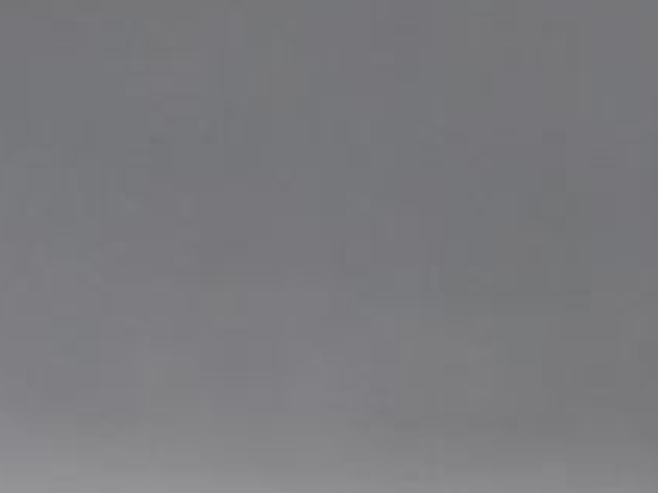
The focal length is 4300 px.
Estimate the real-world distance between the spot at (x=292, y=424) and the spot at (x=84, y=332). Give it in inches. approx 1.3 inches
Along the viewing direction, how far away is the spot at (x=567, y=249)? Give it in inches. 21.9 inches or so.
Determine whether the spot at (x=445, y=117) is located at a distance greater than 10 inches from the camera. Yes.
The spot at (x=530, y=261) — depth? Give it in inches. Roughly 22.0 inches from the viewpoint.
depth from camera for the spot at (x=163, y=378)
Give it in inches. The spot at (x=163, y=378) sits about 22.9 inches away.
